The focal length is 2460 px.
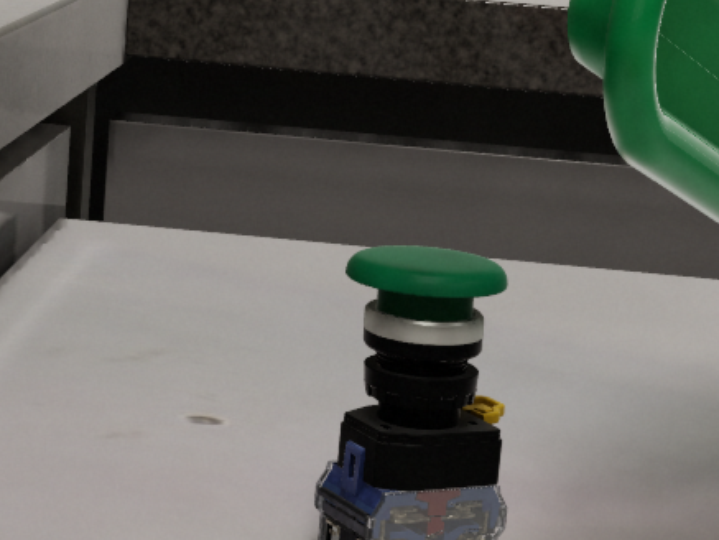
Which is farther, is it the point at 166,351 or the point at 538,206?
the point at 538,206

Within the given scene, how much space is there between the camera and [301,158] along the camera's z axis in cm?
106.2

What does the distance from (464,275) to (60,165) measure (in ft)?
1.62

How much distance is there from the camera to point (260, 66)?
40.70 inches

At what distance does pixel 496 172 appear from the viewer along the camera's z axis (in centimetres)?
105.9

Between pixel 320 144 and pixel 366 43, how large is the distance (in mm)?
55

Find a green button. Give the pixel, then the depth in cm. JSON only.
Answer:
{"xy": [441, 451], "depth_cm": 56.5}

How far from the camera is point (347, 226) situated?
106.6 cm

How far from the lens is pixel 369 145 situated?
1.06 m

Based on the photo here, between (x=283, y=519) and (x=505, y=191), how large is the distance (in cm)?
46.7

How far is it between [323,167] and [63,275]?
216 mm

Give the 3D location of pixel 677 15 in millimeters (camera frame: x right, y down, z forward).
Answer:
(67, -54, 520)

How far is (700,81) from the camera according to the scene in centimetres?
53.9

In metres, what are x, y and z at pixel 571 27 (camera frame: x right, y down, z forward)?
(0.041, -0.047, 0.478)

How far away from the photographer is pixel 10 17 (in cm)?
80.8

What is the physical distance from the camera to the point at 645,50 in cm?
45.3

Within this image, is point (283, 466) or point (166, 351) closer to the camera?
point (283, 466)

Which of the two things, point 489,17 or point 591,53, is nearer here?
point 591,53
